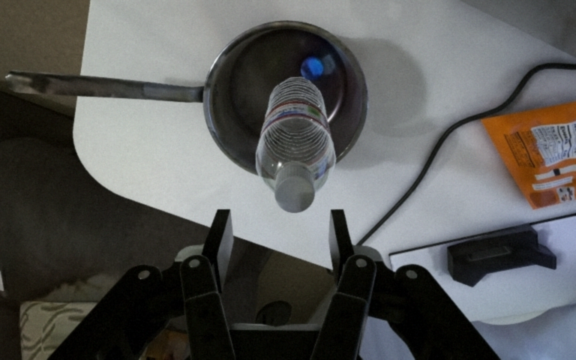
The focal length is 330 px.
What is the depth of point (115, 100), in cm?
39.0
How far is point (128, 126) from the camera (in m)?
0.406
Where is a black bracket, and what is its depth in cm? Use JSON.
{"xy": [471, 265], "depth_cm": 48.3}
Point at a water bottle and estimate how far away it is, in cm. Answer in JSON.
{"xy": [298, 124], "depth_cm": 23.8}
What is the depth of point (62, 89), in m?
0.281
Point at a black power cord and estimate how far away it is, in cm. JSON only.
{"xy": [438, 146], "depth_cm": 40.9}
